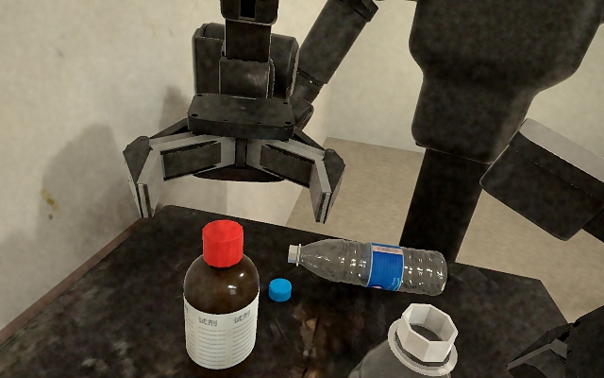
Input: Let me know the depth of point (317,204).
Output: 23.7 centimeters
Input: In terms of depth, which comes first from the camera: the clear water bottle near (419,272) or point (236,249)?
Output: point (236,249)
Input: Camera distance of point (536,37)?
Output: 50.0 centimeters
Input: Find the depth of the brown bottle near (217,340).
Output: 32.2 centimeters
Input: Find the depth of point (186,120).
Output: 28.0 centimeters
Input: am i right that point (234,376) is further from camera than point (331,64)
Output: no
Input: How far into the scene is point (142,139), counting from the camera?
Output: 24.1 centimeters
